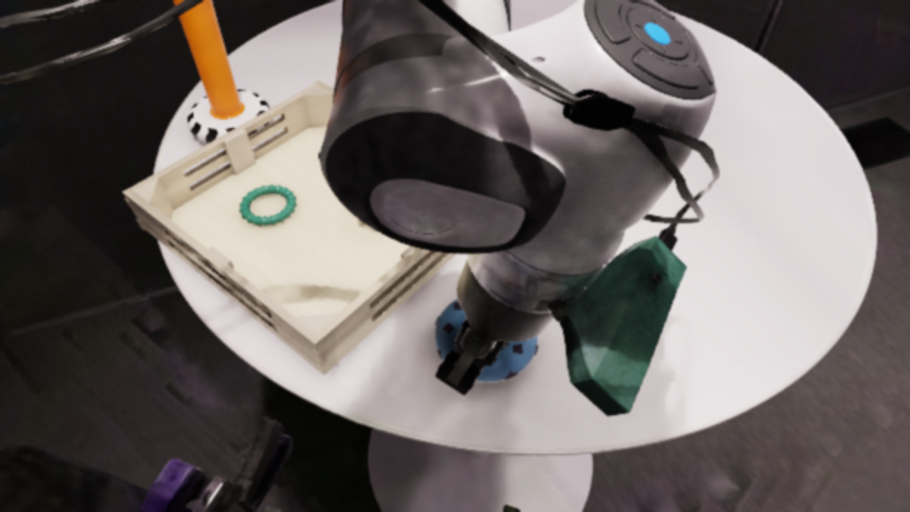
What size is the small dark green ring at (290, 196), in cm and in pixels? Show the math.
Actual span ≈ 6.5 cm
Edges: (238, 205), (297, 205)
Span in the image = 297 - 238 = 59 px
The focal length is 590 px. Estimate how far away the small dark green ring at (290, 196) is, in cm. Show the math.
Depth = focal length · actual span / span in the image = 590 · 6.5 / 59 = 65.0 cm
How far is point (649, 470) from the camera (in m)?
1.57
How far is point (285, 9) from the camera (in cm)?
145.8
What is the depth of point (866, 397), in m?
1.72
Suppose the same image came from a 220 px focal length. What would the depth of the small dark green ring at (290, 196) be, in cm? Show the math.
Depth = focal length · actual span / span in the image = 220 · 6.5 / 59 = 24.2 cm
